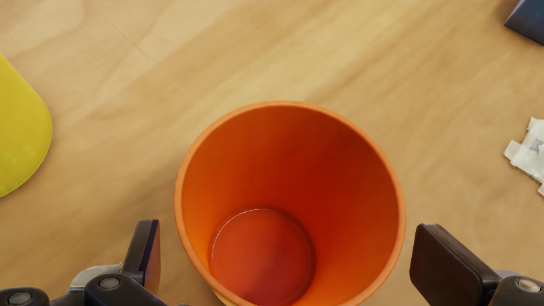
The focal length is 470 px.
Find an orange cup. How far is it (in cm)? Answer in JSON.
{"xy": [298, 207], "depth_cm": 22.8}
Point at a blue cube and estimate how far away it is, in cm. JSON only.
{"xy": [533, 17], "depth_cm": 28.9}
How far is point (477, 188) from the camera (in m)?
0.26
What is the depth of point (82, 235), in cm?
23.2
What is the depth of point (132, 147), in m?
0.25
